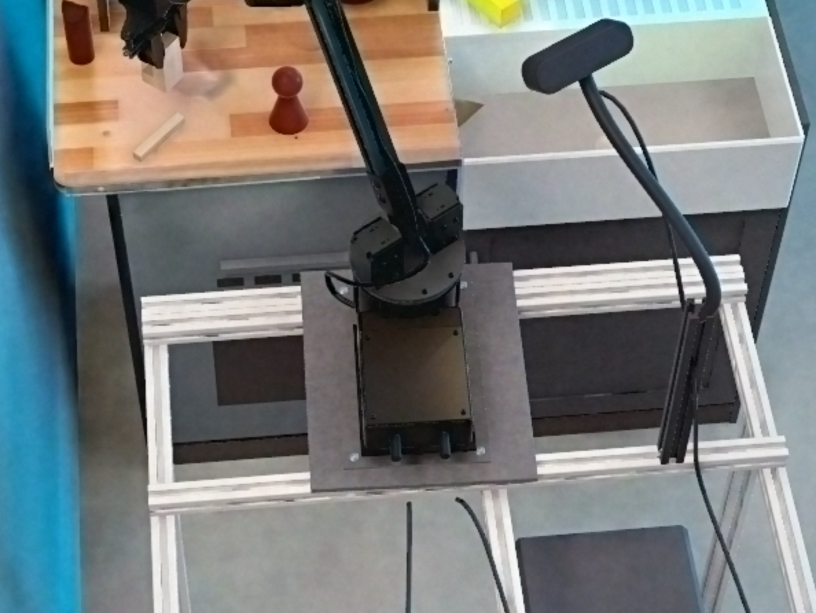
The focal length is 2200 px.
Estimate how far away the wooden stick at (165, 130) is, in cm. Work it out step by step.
Physical size ≈ 6.7 cm
Edges: (134, 159), (183, 115)
Size in pixels = √((183 − 134)² + (159 − 115)²) = 66 px
Distance = focal length × physical size ÷ size in pixels = 2200 × 6.7 ÷ 66 = 223.3 cm
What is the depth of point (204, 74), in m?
2.204
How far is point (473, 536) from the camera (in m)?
2.495
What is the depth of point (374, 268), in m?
1.813
